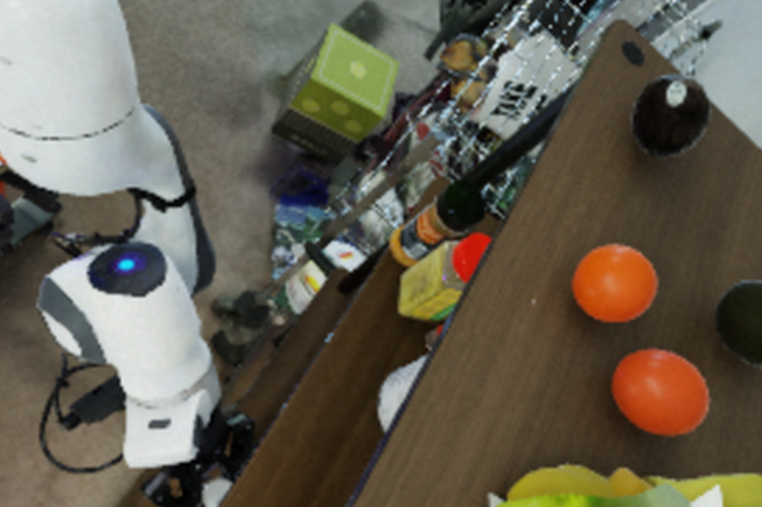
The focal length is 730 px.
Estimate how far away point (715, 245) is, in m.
0.67
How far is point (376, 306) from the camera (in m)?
0.88
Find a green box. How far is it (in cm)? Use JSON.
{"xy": [337, 124], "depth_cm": 205.9}
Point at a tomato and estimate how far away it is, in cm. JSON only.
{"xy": [654, 390], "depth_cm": 49.6}
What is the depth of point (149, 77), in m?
2.00
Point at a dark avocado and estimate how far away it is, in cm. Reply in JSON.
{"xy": [682, 107], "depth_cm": 61.2}
